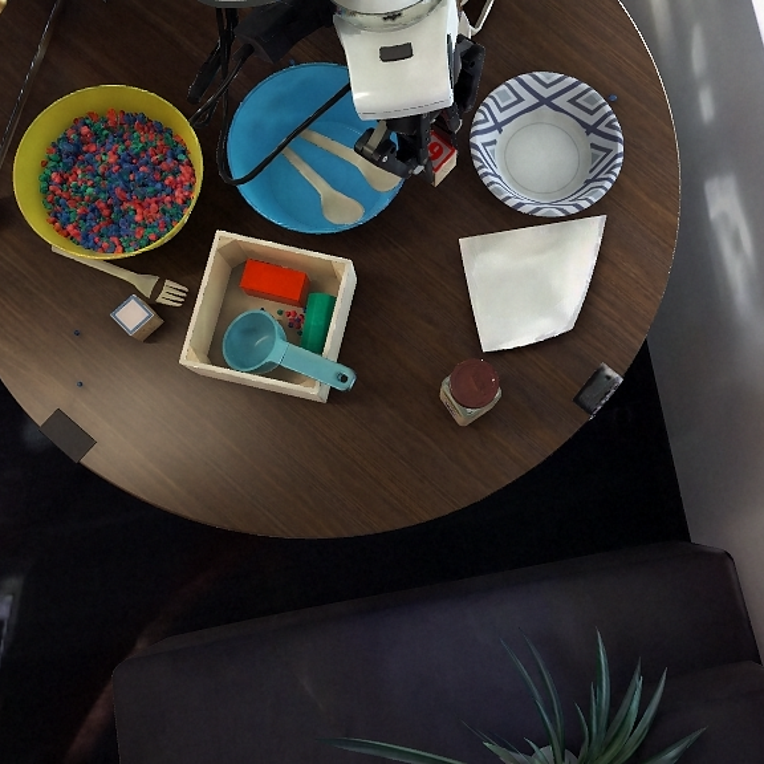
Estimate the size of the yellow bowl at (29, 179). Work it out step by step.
True span ≈ 17.2 cm
Edges: (13, 172), (202, 172)
Span in the image = 202 − 13 = 189 px
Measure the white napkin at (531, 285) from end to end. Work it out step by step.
True span ≈ 12.7 cm
Edges: (469, 296), (591, 275)
Span in the image = √((591 − 469)² + (296 − 275)²) = 124 px
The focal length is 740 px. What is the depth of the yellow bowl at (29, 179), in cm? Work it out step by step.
Distance from the camera = focal length × true span / span in the image = 740 × 17.2 / 189 = 67.3 cm
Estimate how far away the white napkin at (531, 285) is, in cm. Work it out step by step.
Distance from the camera = focal length × true span / span in the image = 740 × 12.7 / 124 = 75.8 cm
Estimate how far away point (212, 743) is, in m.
1.278
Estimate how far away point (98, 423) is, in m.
0.725
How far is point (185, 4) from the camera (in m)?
0.800
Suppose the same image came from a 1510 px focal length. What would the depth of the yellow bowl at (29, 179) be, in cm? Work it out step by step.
Distance from the camera = focal length × true span / span in the image = 1510 × 17.2 / 189 = 137.4 cm
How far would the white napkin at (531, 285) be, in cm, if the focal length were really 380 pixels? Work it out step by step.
Distance from the camera = focal length × true span / span in the image = 380 × 12.7 / 124 = 38.9 cm
